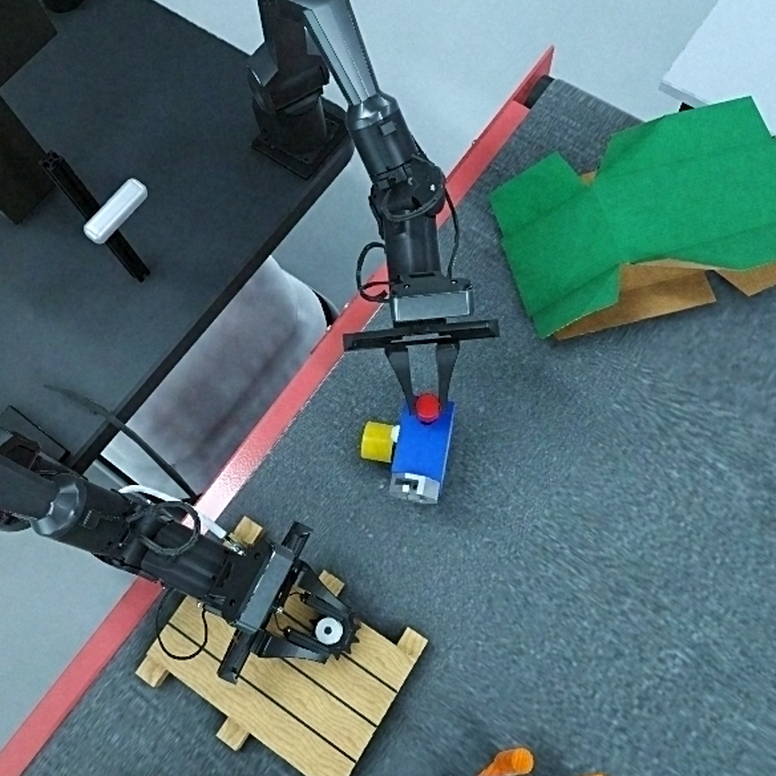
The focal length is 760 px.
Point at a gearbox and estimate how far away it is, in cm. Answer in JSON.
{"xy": [415, 440], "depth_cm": 82.0}
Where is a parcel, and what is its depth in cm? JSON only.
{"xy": [623, 253], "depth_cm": 89.5}
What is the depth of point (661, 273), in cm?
98.3
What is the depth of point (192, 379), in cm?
125.8
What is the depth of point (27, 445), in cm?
81.5
